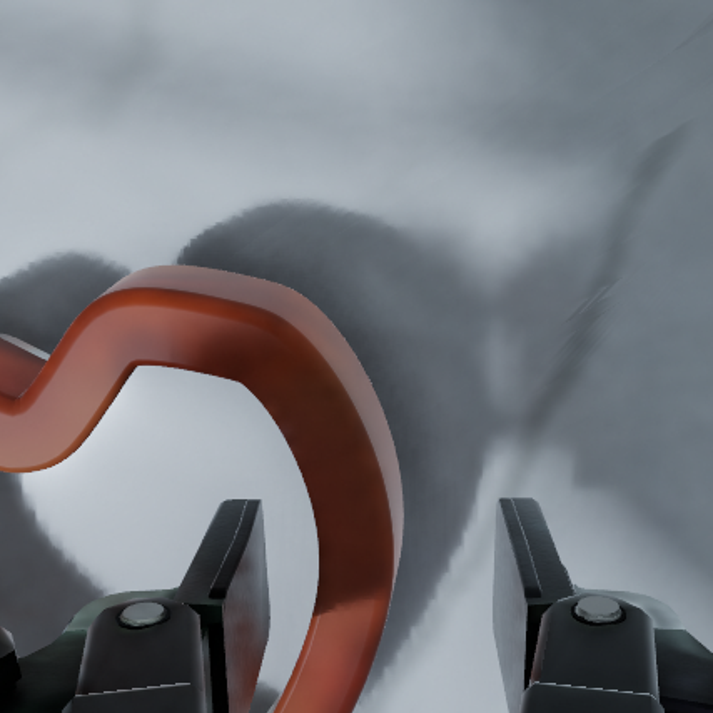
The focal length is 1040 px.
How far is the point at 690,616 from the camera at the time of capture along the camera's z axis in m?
0.197

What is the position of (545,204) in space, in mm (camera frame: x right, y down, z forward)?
(33, -27, 183)

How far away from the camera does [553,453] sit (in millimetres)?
192

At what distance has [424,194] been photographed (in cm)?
18.4

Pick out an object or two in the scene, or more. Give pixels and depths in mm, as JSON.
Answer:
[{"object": "orange-red heart cookie cutter", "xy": [353, 501], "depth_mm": 153}]

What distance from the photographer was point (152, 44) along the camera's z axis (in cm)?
18.1

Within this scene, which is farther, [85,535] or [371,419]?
[85,535]

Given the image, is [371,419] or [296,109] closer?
[371,419]

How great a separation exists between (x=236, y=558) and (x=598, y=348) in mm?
86

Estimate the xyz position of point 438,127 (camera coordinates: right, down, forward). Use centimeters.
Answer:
(1.4, -4.0, 18.1)

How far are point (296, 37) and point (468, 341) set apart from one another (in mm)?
61

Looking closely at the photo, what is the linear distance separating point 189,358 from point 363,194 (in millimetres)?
51

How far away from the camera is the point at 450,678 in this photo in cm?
20.2

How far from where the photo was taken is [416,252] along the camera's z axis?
0.186m

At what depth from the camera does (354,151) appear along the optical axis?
0.599ft

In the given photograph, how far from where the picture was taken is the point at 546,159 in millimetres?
181

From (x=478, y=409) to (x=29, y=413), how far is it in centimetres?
7.9
